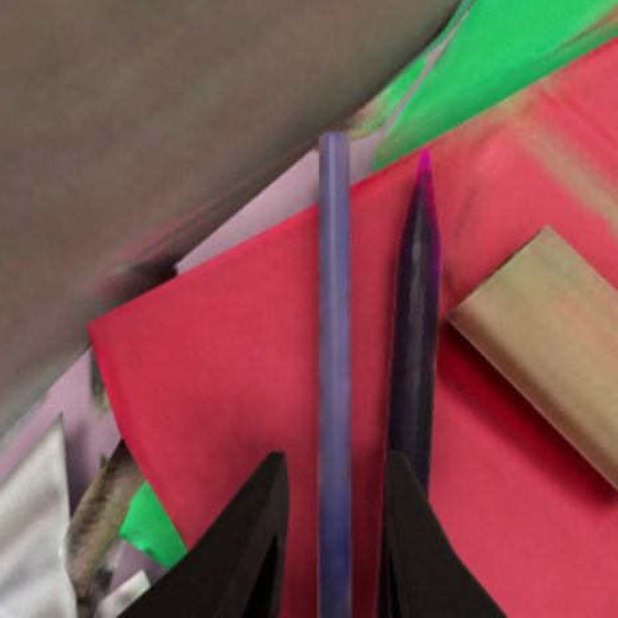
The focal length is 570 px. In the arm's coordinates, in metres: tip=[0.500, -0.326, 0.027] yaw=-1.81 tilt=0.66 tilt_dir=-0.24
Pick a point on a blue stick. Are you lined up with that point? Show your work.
Blue stick: at (337, 375)
Going straight down, the gripper lands at: (342, 457)
Gap right in the image ≈ -0.001 m
Gap up in the image ≈ 0.019 m
Image right, in the arm's axes = (cos(yaw), sin(yaw)) = (cos(-1.81), sin(-1.81)) = (-0.237, -0.972)
Image up, in the arm's axes = (-sin(yaw), cos(yaw)) = (0.972, -0.237)
Move = gap right × image right + gap up × image up = -0.001 × (-0.237, -0.972) + 0.019 × (0.972, -0.237) = (0.019, -0.004) m
Goal = tip + move = (0.500, -0.326) + (0.019, -0.004) = (0.519, -0.330) m
Length of the move = √(0.019² + (-0.004)²) = 0.019 m
Lined up (within 0.02 m)? 0.019 < 0.02, so yes
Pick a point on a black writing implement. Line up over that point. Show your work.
Black writing implement: at (418, 303)
Going straight down, the gripper lands at: (342, 457)
Gap right in the image ≈ 0.019 m
Gap up in the image ≈ 0.037 m
Image right, in the arm's axes = (cos(yaw), sin(yaw)) = (cos(-1.81), sin(-1.81)) = (-0.237, -0.972)
Image up, in the arm's axes = (-sin(yaw), cos(yaw)) = (0.972, -0.237)
Move = gap right × image right + gap up × image up = 0.019 × (-0.237, -0.972) + 0.037 × (0.972, -0.237) = (0.031, -0.027) m
Goal = tip + move = (0.500, -0.326) + (0.031, -0.027) = (0.531, -0.353) m
Length of the move = √(0.031² + (-0.027)²) = 0.041 m
Lined up before the move (within 0.02 m)? 0.041 ≥ 0.02, so no
